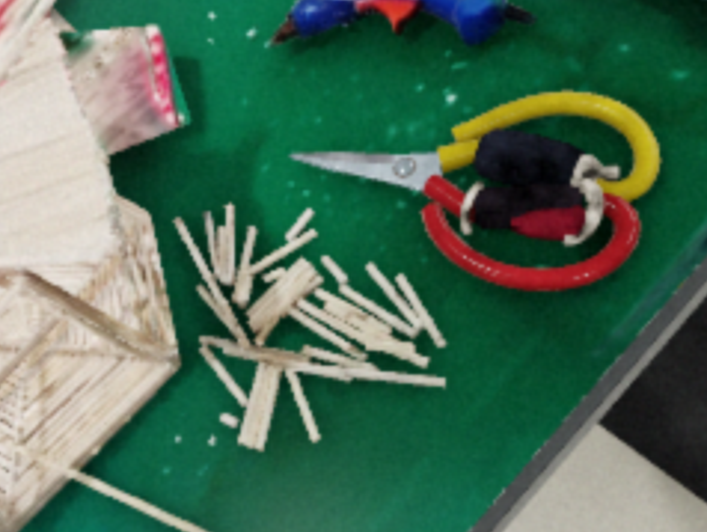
How far off is the spot at column 375, row 331 from the wooden stick model at column 60, row 402? A rough figure will do. Tell me briefly.
It's about 19 cm.
How far is the spot at column 518, row 176 away from the spot at column 304, row 414? A rough figure will do. Tell me briefly.
The distance is about 16 cm.
How far off is the spot at column 40, row 245 from the spot at column 476, row 37? A rough figure will do. Tell me briefly.
Close to 26 cm.
